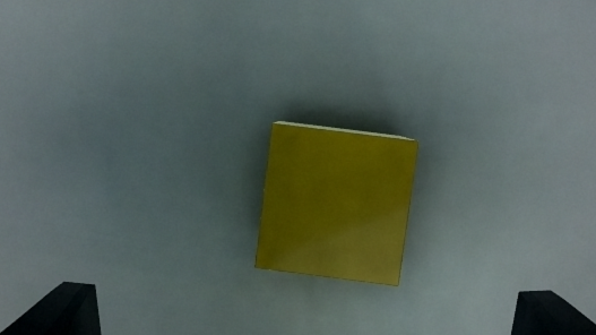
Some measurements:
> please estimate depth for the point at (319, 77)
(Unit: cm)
The camera is 22.9 cm from the point at (319, 77).
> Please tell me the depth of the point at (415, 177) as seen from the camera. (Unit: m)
0.231 m or so.
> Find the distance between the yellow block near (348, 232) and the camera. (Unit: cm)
Somewhere near 19.2 cm.
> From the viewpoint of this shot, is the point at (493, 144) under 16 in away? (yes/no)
Yes
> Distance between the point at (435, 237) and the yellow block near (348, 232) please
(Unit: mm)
It comes to 51 mm.
